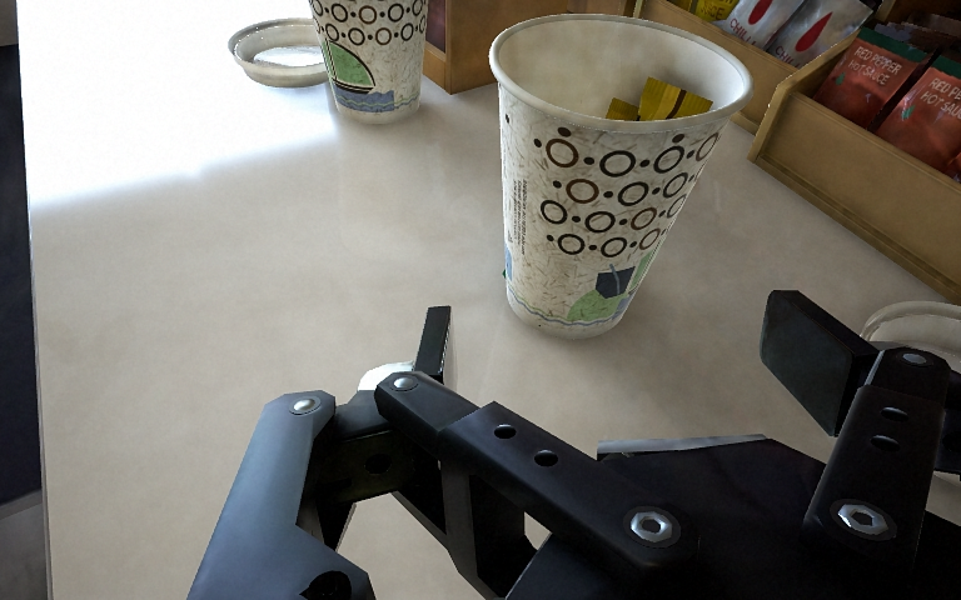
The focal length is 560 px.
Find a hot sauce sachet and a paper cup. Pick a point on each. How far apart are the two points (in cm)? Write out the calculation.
Hot sauce sachet: at (844, 90), depth ≈ 32.3 cm
Paper cup: at (574, 274), depth ≈ 21.9 cm
Offset across the image ≈ 20.4 cm
Depth offset = 32.3 − 21.9 = 10.4 cm
Distance = √(offset across the image² + depth offset²) = √(20.4² + 10.4²) = 22.9 cm
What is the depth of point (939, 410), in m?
0.09
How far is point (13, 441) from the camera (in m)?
1.14
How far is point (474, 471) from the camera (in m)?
0.09
